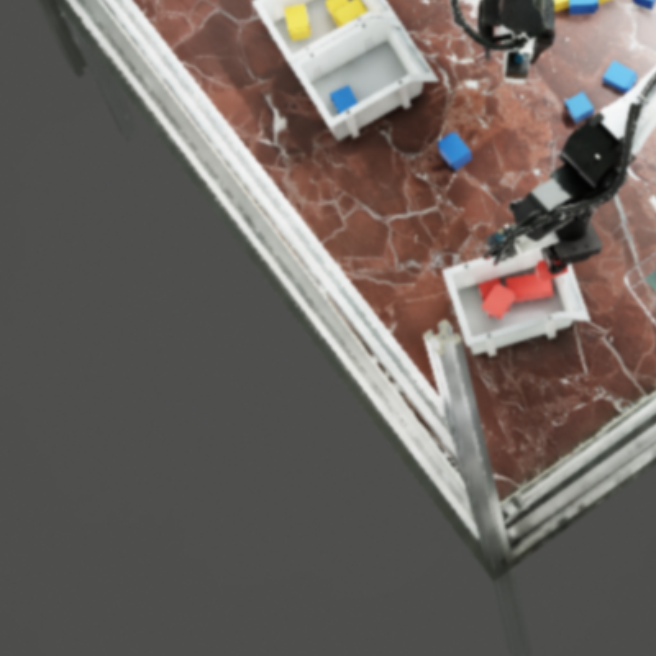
From the white storage bin at <358, 61> to the surface at <473, 191> it is 0.28 m.
From the look of it, the white storage bin at <358, 61> is 3.73 m from the camera.
The surface at <473, 191> lies at roughly 3.65 m from the camera.
The distance between the camera and the surface at <594, 169> comes out to 3.23 m.
The distance from the surface at <445, 181> to the surface at <584, 274> is 0.25 m.
The surface at <584, 274> has a depth from the camera of 3.58 m.
The surface at <558, 415> has a depth from the camera of 3.52 m.
